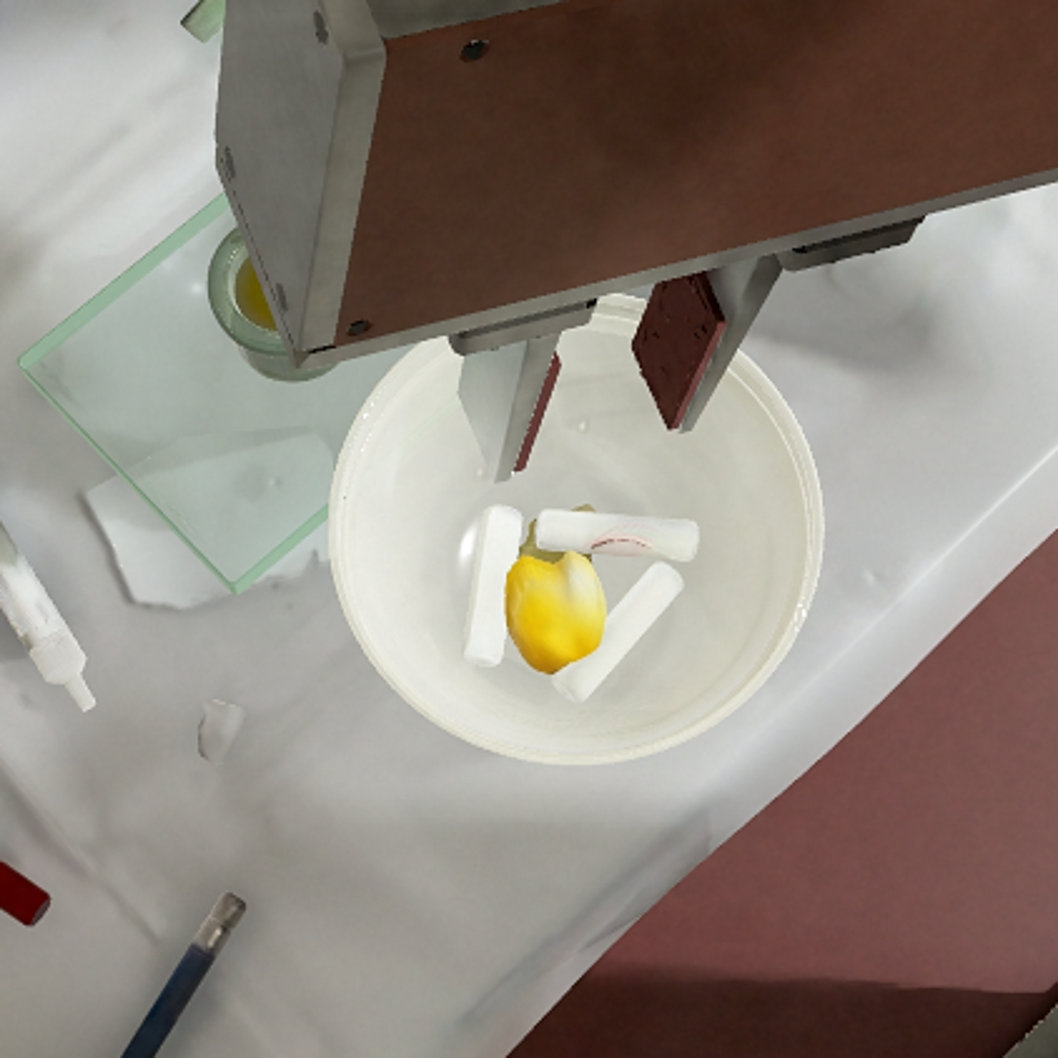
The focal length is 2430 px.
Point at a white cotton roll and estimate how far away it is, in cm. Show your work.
Location: (640, 532)
Opposite edges: (536, 528), (697, 541)
Size in pixels = √((697 − 536)² + (541 − 528)²) = 162 px
Physical size ≈ 3.8 cm
Distance = focal length × physical size / size in pixels = 2430 × 3.8 / 162 = 57.0 cm
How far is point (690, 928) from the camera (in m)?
1.030
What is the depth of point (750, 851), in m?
1.037
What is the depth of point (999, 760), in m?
1.042
